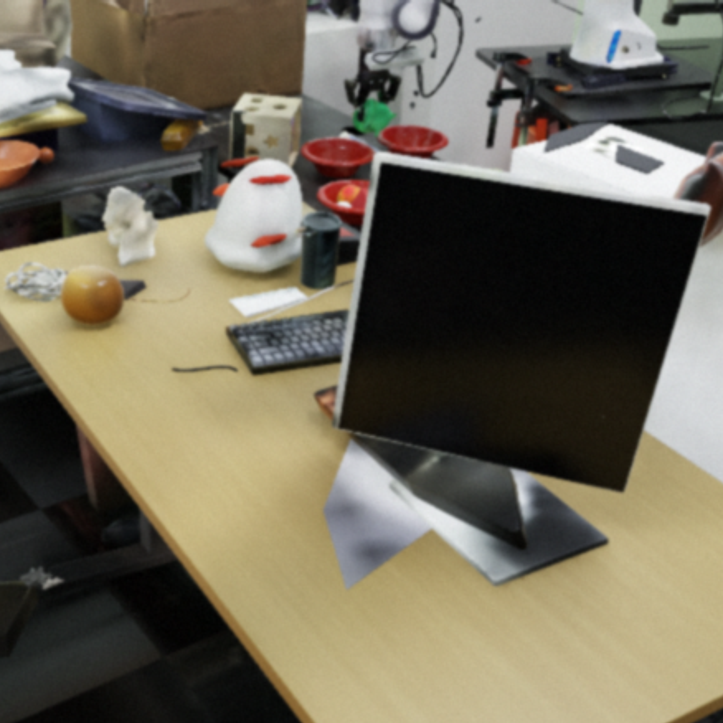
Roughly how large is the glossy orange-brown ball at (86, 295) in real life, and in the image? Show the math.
Real span ≈ 10.9 cm
Edges: (61, 295), (123, 295)
Span in pixels = 123 - 61 = 62 px
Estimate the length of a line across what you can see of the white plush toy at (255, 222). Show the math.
Real span ≈ 21.1 cm
Edges: (248, 270), (266, 160)
Span in pixels = √((266 - 248)² + (270 - 160)²) = 111 px
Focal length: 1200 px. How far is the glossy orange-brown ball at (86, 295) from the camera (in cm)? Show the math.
Depth = focal length × real span / span in pixels = 1200 × 10.9 / 62 = 211.0 cm
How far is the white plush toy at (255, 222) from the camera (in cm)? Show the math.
Depth = focal length × real span / span in pixels = 1200 × 21.1 / 111 = 228.1 cm
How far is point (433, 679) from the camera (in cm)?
143.2
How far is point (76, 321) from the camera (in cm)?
213.2
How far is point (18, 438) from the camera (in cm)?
316.2
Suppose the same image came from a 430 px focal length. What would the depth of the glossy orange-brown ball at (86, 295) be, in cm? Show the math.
Depth = focal length × real span / span in pixels = 430 × 10.9 / 62 = 75.6 cm
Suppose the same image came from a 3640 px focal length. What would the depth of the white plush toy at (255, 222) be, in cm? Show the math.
Depth = focal length × real span / span in pixels = 3640 × 21.1 / 111 = 691.9 cm
